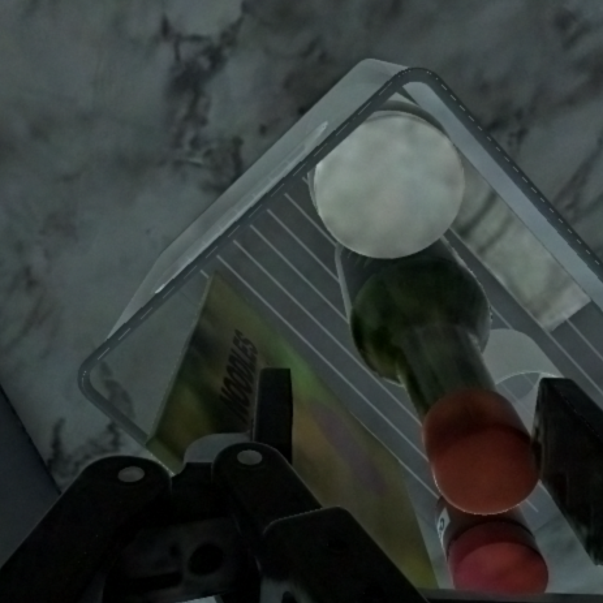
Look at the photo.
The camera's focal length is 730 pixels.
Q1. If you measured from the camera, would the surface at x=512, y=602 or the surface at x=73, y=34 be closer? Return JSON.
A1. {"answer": "surface at x=512, y=602"}

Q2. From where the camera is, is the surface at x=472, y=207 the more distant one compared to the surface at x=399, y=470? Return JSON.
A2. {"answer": false}

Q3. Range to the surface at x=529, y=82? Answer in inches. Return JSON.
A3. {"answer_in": 12.6}

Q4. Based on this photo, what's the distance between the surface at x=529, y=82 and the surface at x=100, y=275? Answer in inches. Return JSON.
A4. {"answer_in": 8.5}

